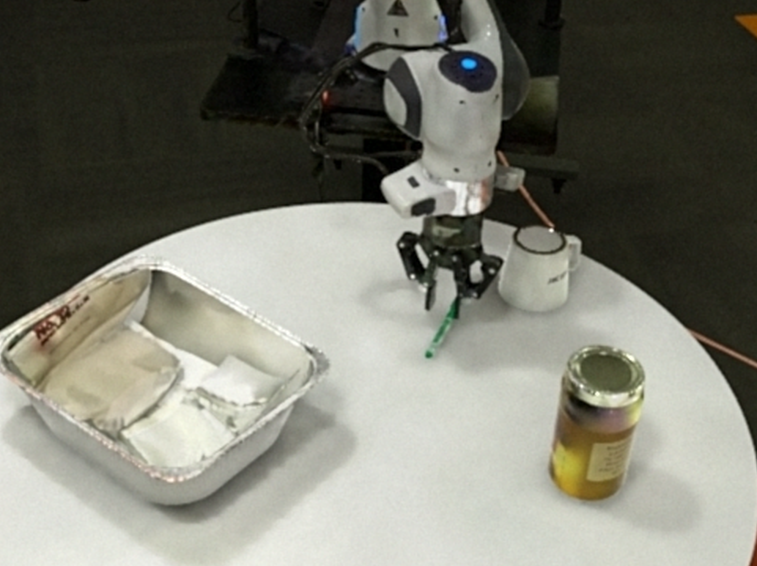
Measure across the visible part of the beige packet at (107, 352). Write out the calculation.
Actual size ≈ 16.1 cm
Opposite edges: (68, 301), (151, 408)
Apparent size = √((151 − 68)² + (408 − 301)²) = 135 px
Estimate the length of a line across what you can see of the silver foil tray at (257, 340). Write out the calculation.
Actual size ≈ 24.9 cm
Opposite edges: (86, 457), (210, 284)
Apparent size = √((210 − 86)² + (457 − 284)²) = 213 px
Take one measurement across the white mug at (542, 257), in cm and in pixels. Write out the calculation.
Actual size ≈ 11.8 cm
Opposite edges: (529, 311), (551, 226)
Apparent size = √((551 − 529)² + (311 − 226)²) = 88 px
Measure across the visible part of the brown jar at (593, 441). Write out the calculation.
Actual size ≈ 8.5 cm
Opposite edges: (552, 434), (630, 449)
Apparent size = √((630 − 552)² + (449 − 434)²) = 79 px
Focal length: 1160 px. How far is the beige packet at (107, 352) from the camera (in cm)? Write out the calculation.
Distance = focal length × actual size ÷ apparent size = 1160 × 16.1 ÷ 135 = 138.3 cm
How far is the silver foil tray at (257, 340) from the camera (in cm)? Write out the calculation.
Distance = focal length × actual size ÷ apparent size = 1160 × 24.9 ÷ 213 = 135.6 cm
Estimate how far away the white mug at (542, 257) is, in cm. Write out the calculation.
Distance = focal length × actual size ÷ apparent size = 1160 × 11.8 ÷ 88 = 155.5 cm
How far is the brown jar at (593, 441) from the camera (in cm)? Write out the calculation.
Distance = focal length × actual size ÷ apparent size = 1160 × 8.5 ÷ 79 = 124.8 cm
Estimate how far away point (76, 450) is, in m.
1.294
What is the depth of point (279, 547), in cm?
120.0
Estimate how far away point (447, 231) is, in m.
1.391
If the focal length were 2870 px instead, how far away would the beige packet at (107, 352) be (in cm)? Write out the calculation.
Distance = focal length × actual size ÷ apparent size = 2870 × 16.1 ÷ 135 = 342.3 cm
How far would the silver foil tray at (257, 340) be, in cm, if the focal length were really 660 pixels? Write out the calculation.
Distance = focal length × actual size ÷ apparent size = 660 × 24.9 ÷ 213 = 77.2 cm
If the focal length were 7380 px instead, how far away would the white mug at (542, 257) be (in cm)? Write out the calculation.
Distance = focal length × actual size ÷ apparent size = 7380 × 11.8 ÷ 88 = 989.6 cm
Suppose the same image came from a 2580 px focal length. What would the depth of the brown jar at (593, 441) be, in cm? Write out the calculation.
Distance = focal length × actual size ÷ apparent size = 2580 × 8.5 ÷ 79 = 277.6 cm
